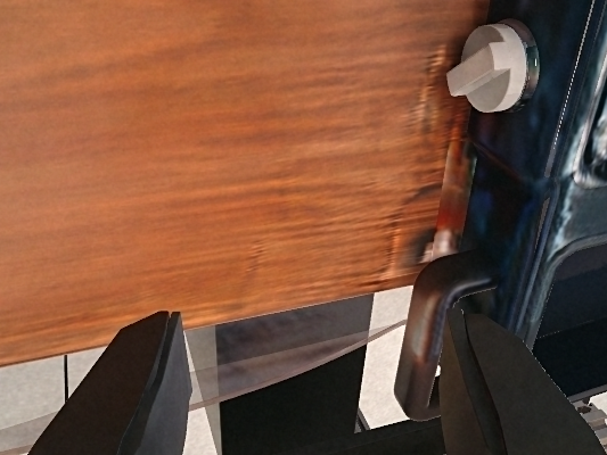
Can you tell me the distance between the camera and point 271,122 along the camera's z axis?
0.645ft

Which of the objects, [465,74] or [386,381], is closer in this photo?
[465,74]

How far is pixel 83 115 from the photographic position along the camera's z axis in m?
0.175

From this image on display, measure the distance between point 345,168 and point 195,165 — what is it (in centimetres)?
5.6

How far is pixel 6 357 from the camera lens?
8.32 inches

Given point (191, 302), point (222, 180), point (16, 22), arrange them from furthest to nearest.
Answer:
point (191, 302)
point (222, 180)
point (16, 22)

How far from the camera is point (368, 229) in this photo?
9.31 inches

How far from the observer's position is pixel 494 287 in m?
0.231

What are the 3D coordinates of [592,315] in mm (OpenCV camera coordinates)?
(156, 47, 314)

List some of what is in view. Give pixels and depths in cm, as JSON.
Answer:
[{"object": "stove knob", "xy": [501, 73], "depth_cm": 18.3}]

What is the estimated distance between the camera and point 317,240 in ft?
0.757

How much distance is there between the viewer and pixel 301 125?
0.659 ft

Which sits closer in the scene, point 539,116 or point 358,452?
point 539,116

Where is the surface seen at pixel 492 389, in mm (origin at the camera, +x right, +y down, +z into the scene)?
(31, 26, 95)

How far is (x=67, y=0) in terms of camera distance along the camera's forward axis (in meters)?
0.157

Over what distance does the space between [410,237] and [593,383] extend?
12.5cm

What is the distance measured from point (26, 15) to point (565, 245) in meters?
0.190

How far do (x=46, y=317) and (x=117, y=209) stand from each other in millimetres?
49
